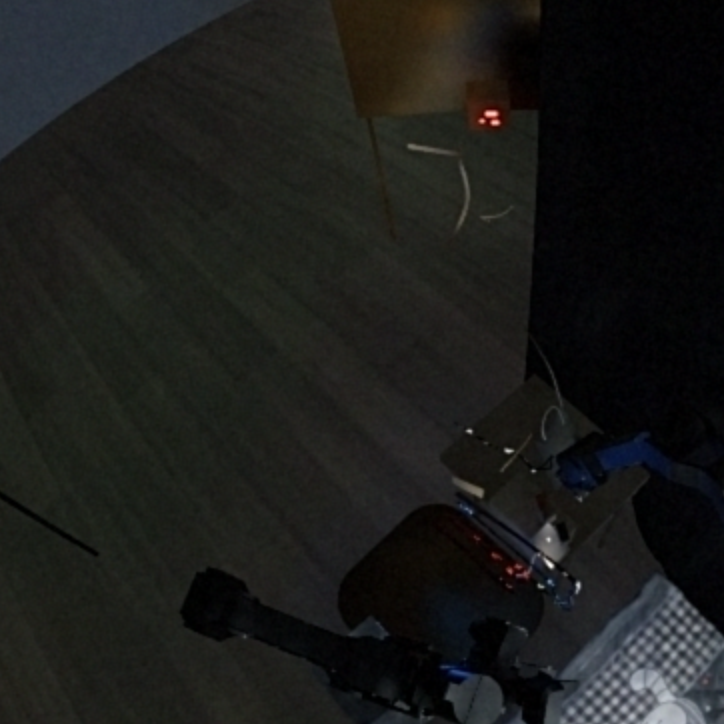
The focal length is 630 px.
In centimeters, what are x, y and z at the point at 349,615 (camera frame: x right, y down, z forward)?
(-4.0, 67.5, 159.8)

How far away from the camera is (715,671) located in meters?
0.817

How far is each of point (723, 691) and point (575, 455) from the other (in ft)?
1.534

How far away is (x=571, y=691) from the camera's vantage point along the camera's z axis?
2.163 ft

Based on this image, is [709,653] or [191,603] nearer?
[191,603]

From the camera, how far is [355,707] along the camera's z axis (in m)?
0.904

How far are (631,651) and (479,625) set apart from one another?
0.369 metres

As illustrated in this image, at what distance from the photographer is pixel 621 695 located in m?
0.831

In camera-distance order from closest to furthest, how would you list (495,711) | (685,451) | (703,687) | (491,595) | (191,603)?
(495,711)
(685,451)
(191,603)
(703,687)
(491,595)

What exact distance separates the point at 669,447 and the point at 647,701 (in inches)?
18.39

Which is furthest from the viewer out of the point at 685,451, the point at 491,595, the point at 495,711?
the point at 491,595

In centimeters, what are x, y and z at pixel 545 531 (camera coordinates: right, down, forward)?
(33.9, 30.6, 110.0)

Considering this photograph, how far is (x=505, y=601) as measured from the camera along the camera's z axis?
1.546 meters

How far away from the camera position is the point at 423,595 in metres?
1.593

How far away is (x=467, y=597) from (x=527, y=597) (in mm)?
162

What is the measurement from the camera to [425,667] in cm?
60.9

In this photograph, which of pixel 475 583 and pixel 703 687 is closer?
pixel 703 687

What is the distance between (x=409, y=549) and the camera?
1.671 m

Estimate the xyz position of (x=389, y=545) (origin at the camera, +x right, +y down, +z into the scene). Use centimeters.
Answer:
(7.3, 50.3, 168.7)

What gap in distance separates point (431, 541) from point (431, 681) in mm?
1095

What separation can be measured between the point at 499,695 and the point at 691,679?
49.3cm

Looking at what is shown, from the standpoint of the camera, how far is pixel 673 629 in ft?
2.860

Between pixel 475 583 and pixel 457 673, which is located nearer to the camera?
pixel 457 673
